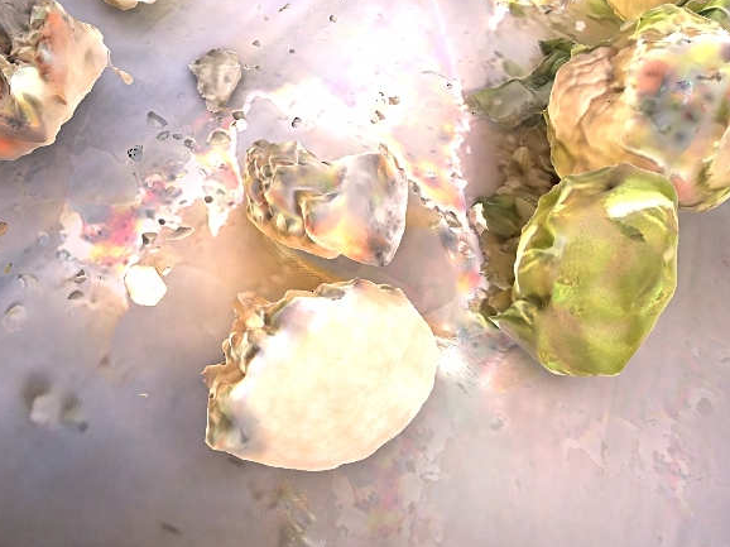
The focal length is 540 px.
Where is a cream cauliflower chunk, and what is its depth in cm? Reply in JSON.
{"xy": [311, 389], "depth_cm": 25.3}
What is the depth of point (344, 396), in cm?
25.9
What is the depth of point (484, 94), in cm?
50.5
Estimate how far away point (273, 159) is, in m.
0.316
